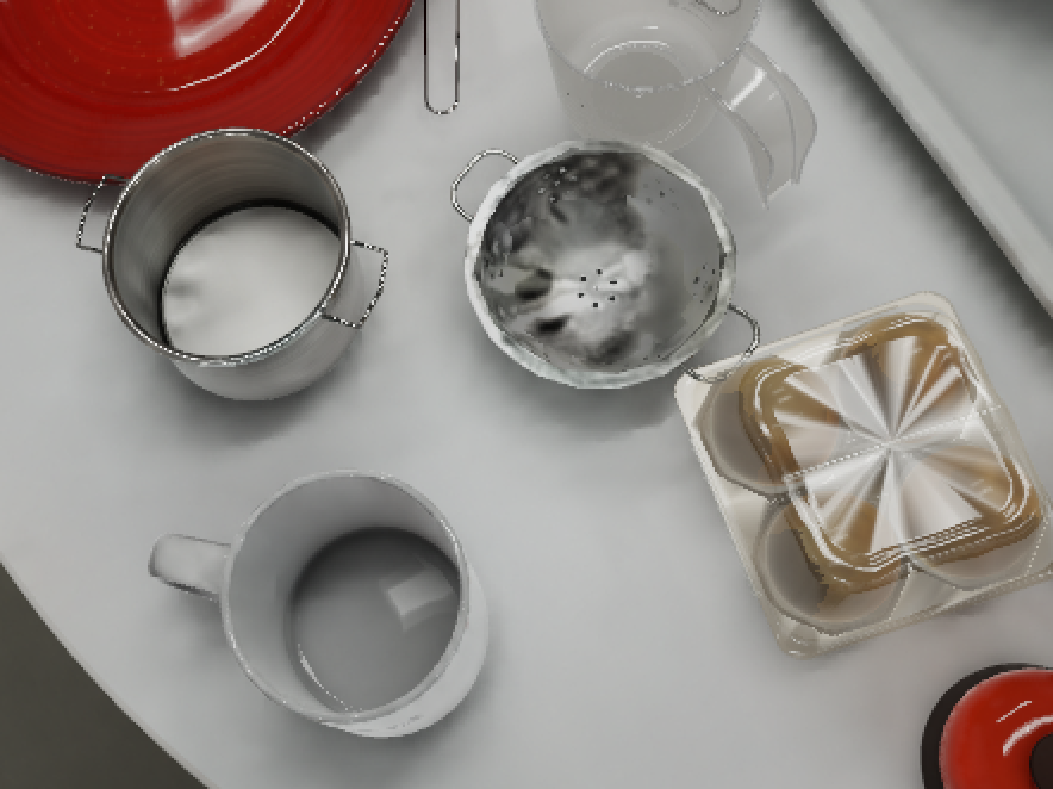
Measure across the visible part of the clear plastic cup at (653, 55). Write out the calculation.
Real span: about 8.2 cm
Endpoints: (557, 90), (759, 18)
Apparent span = sqrt((759 - 557)^2 + (90 - 18)^2) = 214 px
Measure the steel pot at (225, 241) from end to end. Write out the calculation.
Real span: about 11.1 cm
Endpoints: (158, 152), (321, 378)
Apparent span = sqrt((321 - 158)^2 + (378 - 152)^2) = 279 px
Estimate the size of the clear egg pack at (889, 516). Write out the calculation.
Real span: about 10.6 cm
Endpoints: (823, 324), (926, 621)
Apparent span = sqrt((926 - 823)^2 + (621 - 324)^2) = 314 px
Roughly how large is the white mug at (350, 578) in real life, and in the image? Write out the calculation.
Real span: about 8.1 cm
Endpoints: (248, 678), (430, 500)
Apparent span = sqrt((430 - 248)^2 + (678 - 500)^2) = 255 px
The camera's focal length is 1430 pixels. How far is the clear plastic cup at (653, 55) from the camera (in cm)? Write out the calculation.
Distance = focal length * real span / apparent span = 1430 * 8.2 / 214 = 54.8 cm
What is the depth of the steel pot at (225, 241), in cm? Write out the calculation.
Distance = focal length * real span / apparent span = 1430 * 11.1 / 279 = 56.9 cm
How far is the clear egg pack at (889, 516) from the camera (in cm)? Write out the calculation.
Distance = focal length * real span / apparent span = 1430 * 10.6 / 314 = 48.3 cm
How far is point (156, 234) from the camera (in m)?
0.59
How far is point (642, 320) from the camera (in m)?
0.56
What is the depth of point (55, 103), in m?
0.64
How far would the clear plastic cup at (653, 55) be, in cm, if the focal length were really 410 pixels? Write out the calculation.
Distance = focal length * real span / apparent span = 410 * 8.2 / 214 = 15.7 cm
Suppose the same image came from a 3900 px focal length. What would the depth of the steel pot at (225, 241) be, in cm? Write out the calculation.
Distance = focal length * real span / apparent span = 3900 * 11.1 / 279 = 155.2 cm
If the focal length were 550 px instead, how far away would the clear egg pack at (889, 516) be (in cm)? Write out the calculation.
Distance = focal length * real span / apparent span = 550 * 10.6 / 314 = 18.6 cm
